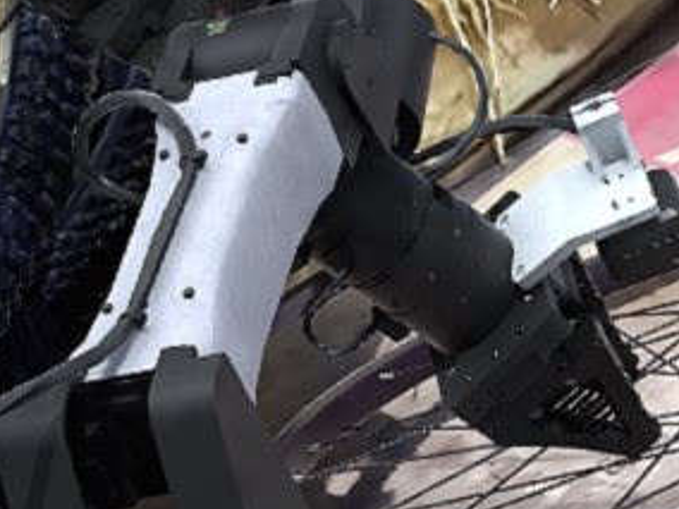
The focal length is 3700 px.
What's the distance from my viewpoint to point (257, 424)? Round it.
about 133 centimeters
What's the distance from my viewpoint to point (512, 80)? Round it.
about 244 centimeters
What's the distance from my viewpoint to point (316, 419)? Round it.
about 205 centimeters
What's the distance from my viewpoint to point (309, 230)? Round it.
about 152 centimeters
